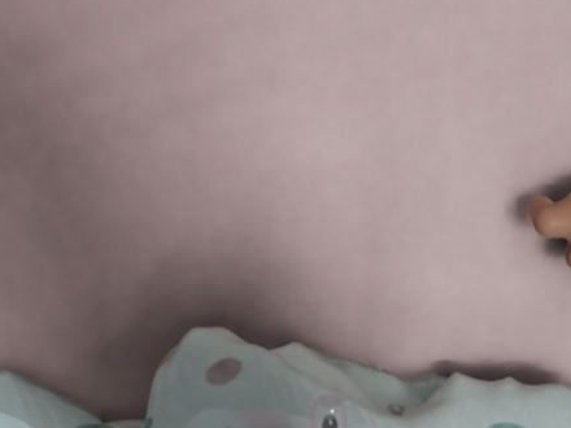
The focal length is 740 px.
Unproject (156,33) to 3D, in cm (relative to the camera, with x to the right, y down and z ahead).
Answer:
(-3.8, -5.5, 24.1)

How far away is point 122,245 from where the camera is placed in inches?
10.09

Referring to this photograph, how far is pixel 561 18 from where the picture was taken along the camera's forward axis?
0.742 ft

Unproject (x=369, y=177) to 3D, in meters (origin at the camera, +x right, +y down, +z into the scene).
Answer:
(0.028, -0.012, 0.242)

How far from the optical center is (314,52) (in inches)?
9.32

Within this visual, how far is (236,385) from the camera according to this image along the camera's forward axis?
219mm

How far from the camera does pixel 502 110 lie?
23.3 centimetres

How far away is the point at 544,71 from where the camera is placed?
0.754 feet

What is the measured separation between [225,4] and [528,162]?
107 mm

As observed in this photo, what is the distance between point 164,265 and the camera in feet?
0.84

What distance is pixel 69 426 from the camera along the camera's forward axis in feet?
0.84

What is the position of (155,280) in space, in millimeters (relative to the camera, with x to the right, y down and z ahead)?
(-43, 23, 257)

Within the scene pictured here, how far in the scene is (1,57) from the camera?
0.25 meters
